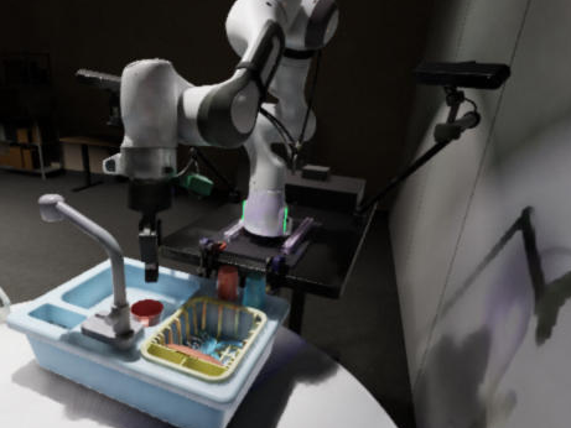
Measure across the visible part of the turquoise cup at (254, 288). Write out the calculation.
Real span ≈ 6.1 cm
Endpoints: (254, 272), (254, 308)
Span in pixels = 308 - 272 = 36 px
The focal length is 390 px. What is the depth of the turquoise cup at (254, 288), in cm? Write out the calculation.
Distance = focal length × real span / span in pixels = 390 × 6.1 / 36 = 66.1 cm
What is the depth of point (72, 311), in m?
0.626
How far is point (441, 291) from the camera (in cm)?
186.2
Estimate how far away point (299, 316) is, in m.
2.226
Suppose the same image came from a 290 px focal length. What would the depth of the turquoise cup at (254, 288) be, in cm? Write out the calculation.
Distance = focal length × real span / span in pixels = 290 × 6.1 / 36 = 49.1 cm
